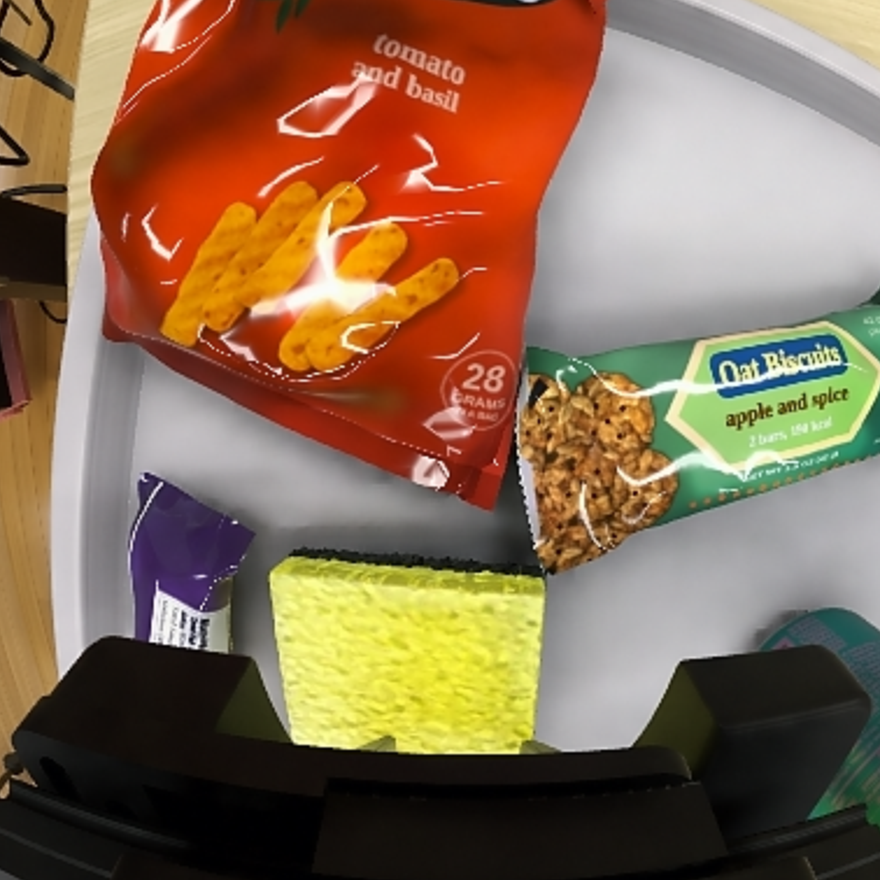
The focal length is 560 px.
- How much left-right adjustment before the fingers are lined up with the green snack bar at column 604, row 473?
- right 34 millimetres
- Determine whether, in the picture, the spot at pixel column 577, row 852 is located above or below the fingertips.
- below
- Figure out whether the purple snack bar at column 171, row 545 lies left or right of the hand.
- left
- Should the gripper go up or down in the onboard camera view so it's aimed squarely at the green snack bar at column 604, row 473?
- up
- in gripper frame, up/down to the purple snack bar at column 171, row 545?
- up 60 millimetres
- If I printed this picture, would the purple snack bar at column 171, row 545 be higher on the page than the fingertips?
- yes
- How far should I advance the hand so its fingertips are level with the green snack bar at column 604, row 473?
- around 10 millimetres
